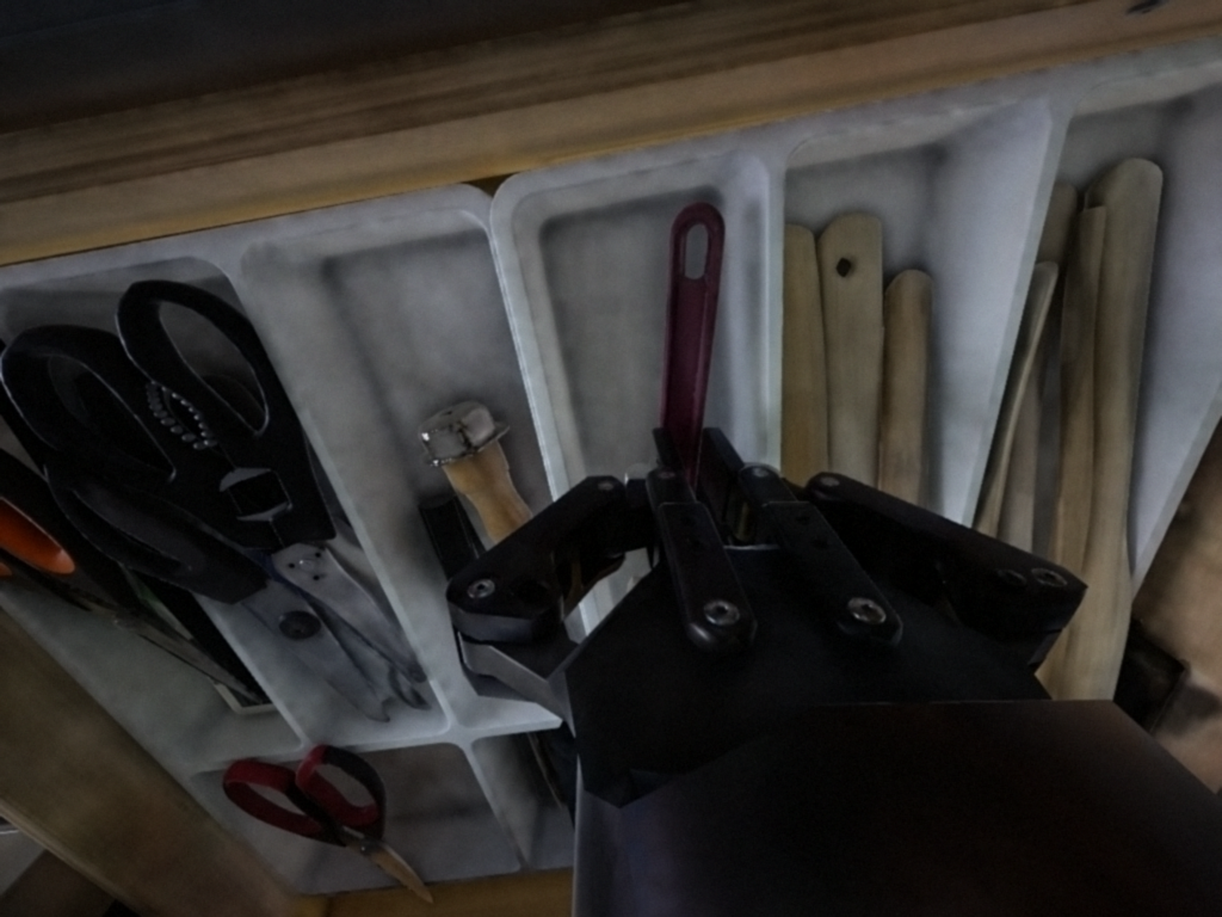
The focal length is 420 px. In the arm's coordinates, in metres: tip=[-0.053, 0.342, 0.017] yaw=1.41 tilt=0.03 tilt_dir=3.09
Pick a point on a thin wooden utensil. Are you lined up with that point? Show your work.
Thin wooden utensil: pixel (1079, 463)
Going straight down, the gripper lands at: (680, 444)
Gap right in the picture ≈ 0.190 m
Gap up in the picture ≈ -0.015 m
Picture right, in the arm's axes = (cos(yaw), sin(yaw)) = (cos(1.41), sin(1.41)) = (0.160, 0.987)
Picture up, in the arm's axes = (-sin(yaw), cos(yaw)) = (-0.987, 0.160)
Move = gap right × picture right + gap up × picture up = 0.190 × (0.160, 0.987) + (-0.015) × (-0.987, 0.160) = (0.045, 0.185) m
Target = tip + move = (-0.053, 0.342) + (0.045, 0.185) = (-0.008, 0.527) m
Distance to move = √(0.045² + 0.185²) = 0.190 m
Lined up (within 0.02 m)? 0.190 ≥ 0.02, so no
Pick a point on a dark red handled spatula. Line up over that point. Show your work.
Dark red handled spatula: pixel (690, 393)
Going straight down, the gripper lands at: (680, 444)
Gap right in the picture ≈ 0.002 m
Gap up in the picture ≈ 0.023 m
Picture right, in the arm's axes = (cos(yaw), sin(yaw)) = (cos(1.41), sin(1.41)) = (0.160, 0.987)
Picture up, in the arm's axes = (-sin(yaw), cos(yaw)) = (-0.987, 0.160)
Move = gap right × picture right + gap up × picture up = 0.002 × (0.160, 0.987) + 0.023 × (-0.987, 0.160) = (-0.022, 0.006) m
Target = tip + move = (-0.053, 0.342) + (-0.022, 0.006) = (-0.075, 0.348) m
Distance to move = √((-0.022)² + 0.006²) = 0.023 m
Lined up to begin with (within 0.02 m)? 0.023 ≥ 0.02, so no
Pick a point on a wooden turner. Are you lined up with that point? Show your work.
Wooden turner: pixel (839, 301)
Going straight down, the gripper lands at: (680, 444)
Gap right in the picture ≈ 0.073 m
Gap up in the picture ≈ 0.054 m
Picture right, in the arm's axes = (cos(yaw), sin(yaw)) = (cos(1.41), sin(1.41)) = (0.160, 0.987)
Picture up, in the arm's axes = (-sin(yaw), cos(yaw)) = (-0.987, 0.160)
Move = gap right × picture right + gap up × picture up = 0.073 × (0.160, 0.987) + 0.054 × (-0.987, 0.160) = (-0.042, 0.081) m
Target = tip + move = (-0.053, 0.342) + (-0.042, 0.081) = (-0.095, 0.423) m
Distance to move = √((-0.042)² + 0.081²) = 0.091 m
Lined up (within 0.02 m)? 0.091 ≥ 0.02, so no
